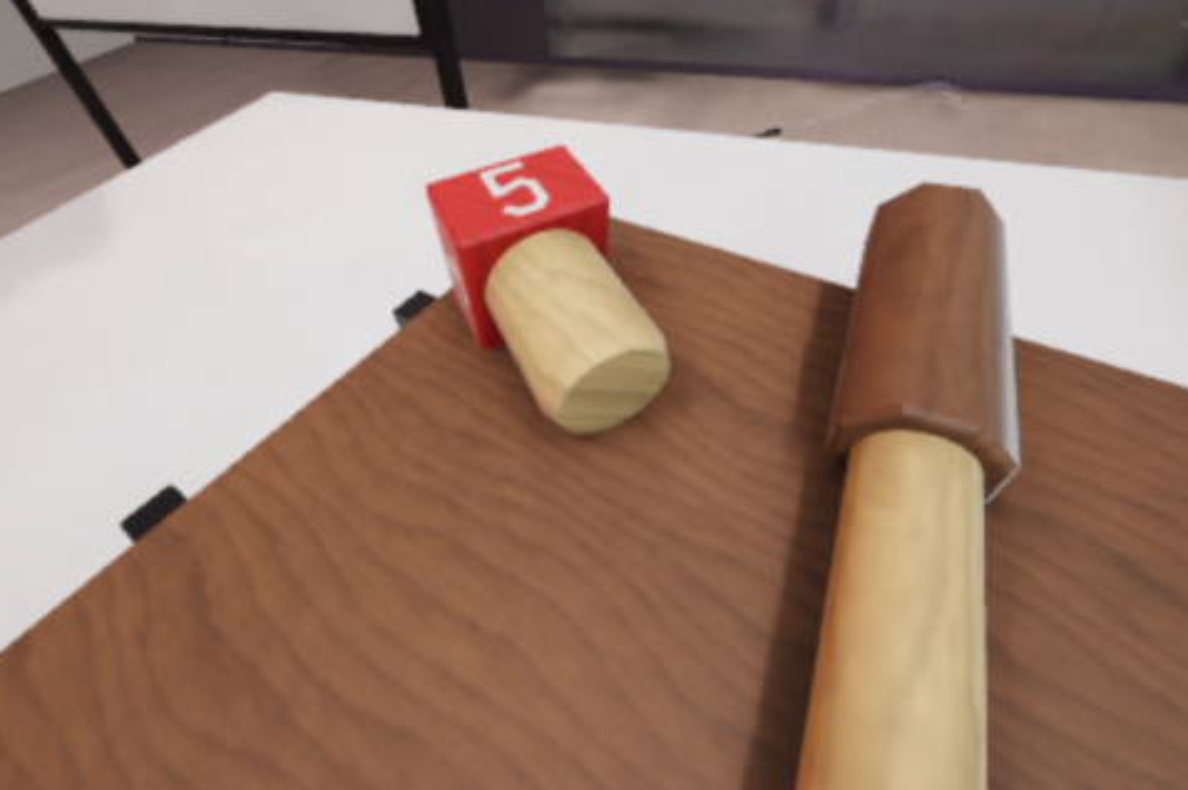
| the red numbered block max extent | 0.055 m |
